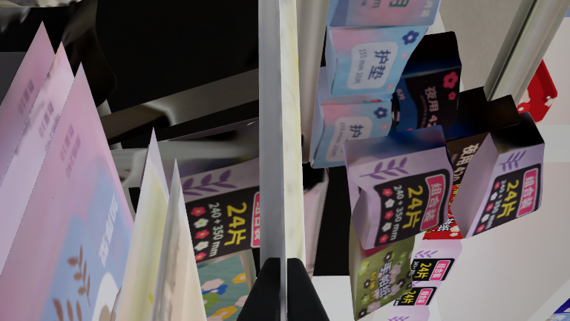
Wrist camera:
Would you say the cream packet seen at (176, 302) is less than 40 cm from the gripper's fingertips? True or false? True
